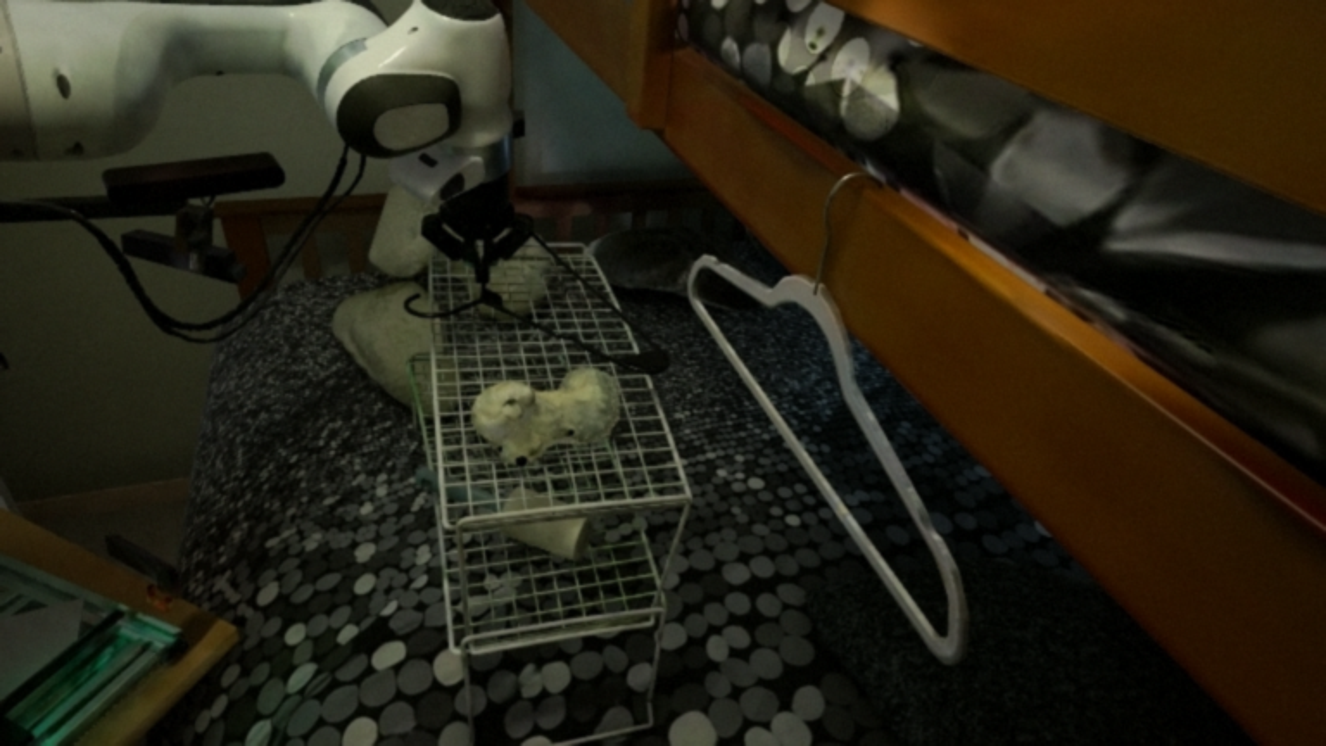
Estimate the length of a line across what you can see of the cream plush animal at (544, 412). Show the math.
Actual size: about 15.5 cm
Edges: (480, 434), (617, 388)
Apparent size = sqrt((617 - 480)^2 + (434 - 388)^2) = 145 px
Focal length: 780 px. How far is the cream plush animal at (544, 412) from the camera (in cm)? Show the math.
Distance = focal length * actual size / apparent size = 780 * 15.5 / 145 = 83.4 cm
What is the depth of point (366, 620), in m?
1.04
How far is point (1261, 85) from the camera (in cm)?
27.4
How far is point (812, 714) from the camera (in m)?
1.01
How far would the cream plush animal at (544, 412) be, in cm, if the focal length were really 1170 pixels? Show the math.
Distance = focal length * actual size / apparent size = 1170 * 15.5 / 145 = 125.1 cm
